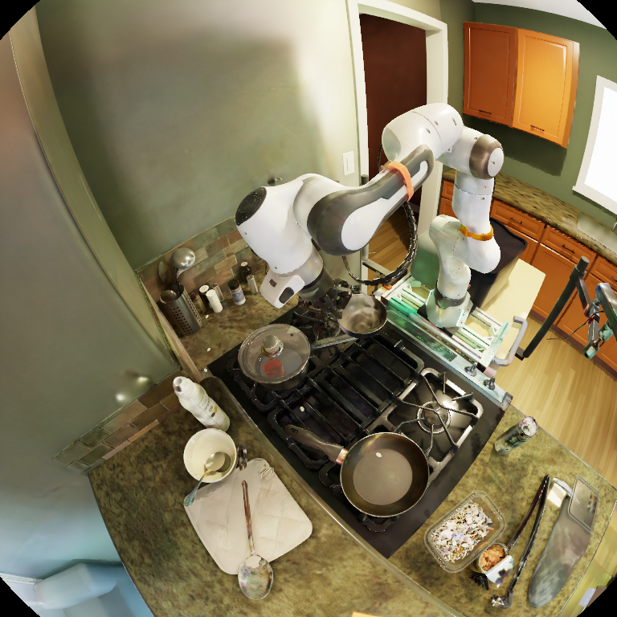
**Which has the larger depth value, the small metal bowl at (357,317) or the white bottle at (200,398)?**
the small metal bowl

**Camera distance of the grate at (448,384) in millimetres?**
727mm

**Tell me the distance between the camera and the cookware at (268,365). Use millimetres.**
679mm

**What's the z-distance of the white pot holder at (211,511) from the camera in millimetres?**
435mm

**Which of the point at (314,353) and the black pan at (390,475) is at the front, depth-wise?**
the black pan at (390,475)

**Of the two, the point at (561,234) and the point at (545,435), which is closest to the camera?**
the point at (545,435)

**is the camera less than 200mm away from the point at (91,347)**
no

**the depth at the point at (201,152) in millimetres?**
797mm

